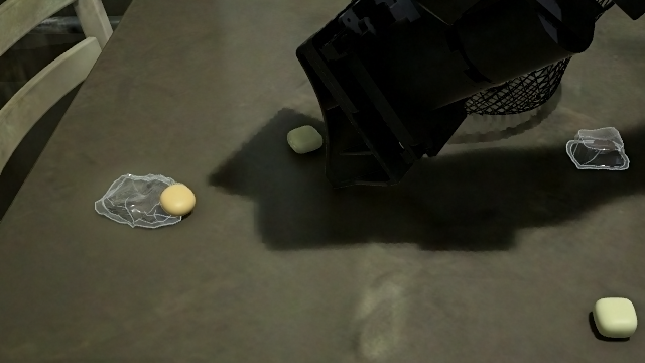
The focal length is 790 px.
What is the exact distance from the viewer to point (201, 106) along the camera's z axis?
24.50 inches

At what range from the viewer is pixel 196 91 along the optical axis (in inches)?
25.10

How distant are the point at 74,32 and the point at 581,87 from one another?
3.065 ft

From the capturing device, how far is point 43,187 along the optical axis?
55.2 centimetres

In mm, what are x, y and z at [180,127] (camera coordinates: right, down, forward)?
(-107, -41, 602)

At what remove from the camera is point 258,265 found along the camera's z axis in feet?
1.629

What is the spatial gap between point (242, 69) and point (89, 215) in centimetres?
19.6

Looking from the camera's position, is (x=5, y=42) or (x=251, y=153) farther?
(x=5, y=42)

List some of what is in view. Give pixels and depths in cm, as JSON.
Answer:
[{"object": "black wire basket", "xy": [542, 102], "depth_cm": 59.2}, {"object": "gummy sweet", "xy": [173, 196], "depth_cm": 52.3}, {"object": "plastic wrapper", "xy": [127, 195], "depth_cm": 52.9}]

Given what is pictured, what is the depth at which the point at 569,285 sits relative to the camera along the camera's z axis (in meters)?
0.483

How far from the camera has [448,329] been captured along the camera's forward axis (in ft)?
1.506

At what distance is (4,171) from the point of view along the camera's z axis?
163.5 centimetres

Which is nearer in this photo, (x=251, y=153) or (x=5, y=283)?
(x=5, y=283)

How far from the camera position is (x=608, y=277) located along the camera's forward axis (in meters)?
0.488

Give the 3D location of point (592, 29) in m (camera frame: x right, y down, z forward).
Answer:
(0.140, -0.079, 0.412)

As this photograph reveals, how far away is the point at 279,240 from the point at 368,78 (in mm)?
127

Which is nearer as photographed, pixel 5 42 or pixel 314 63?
pixel 314 63

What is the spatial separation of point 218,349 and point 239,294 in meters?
0.041
